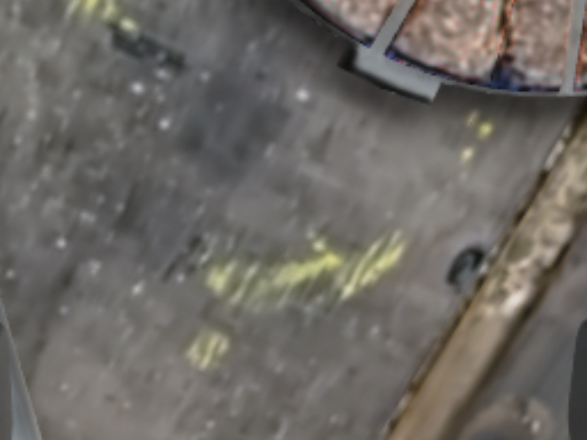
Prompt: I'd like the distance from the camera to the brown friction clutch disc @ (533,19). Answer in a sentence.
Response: It's about 18.8 cm away.

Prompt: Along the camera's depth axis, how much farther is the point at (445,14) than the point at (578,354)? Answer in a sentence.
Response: It's 7.5 cm farther away.

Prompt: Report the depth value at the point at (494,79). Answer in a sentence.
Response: That's 19.1 cm.

